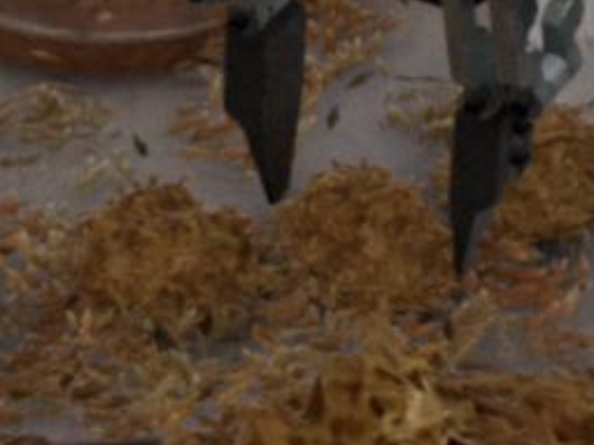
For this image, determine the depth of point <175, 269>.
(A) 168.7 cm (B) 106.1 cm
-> B
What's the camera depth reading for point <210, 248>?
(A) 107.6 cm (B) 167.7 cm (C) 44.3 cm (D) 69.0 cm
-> A
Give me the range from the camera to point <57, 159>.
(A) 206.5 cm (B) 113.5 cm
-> B
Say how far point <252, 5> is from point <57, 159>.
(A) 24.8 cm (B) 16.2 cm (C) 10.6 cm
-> C
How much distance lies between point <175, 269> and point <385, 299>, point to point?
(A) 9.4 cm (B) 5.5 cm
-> B
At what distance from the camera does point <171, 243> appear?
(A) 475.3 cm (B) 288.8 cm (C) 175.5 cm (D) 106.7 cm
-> D
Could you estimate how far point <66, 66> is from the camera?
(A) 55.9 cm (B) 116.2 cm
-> B
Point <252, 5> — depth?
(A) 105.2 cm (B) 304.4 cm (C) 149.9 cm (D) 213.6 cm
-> A
